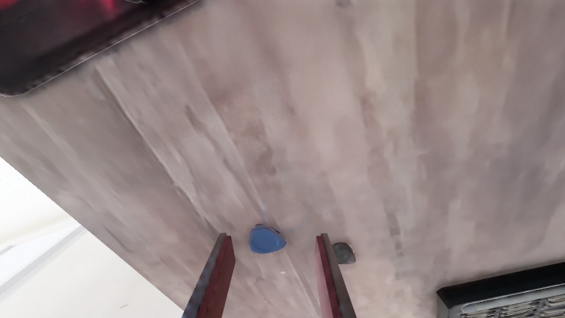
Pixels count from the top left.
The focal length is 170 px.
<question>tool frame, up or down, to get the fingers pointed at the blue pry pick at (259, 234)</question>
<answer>down</answer>
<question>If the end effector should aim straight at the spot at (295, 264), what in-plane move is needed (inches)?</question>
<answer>right 0.6; down 2.1</answer>
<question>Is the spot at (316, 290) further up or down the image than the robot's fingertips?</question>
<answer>down</answer>
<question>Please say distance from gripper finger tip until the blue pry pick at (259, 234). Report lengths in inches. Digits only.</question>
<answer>1.2</answer>
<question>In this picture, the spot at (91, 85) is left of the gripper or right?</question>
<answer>left</answer>
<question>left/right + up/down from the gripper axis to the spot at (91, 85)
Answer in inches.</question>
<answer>left 3.5; up 3.5</answer>
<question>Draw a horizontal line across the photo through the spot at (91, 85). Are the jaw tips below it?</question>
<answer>yes</answer>
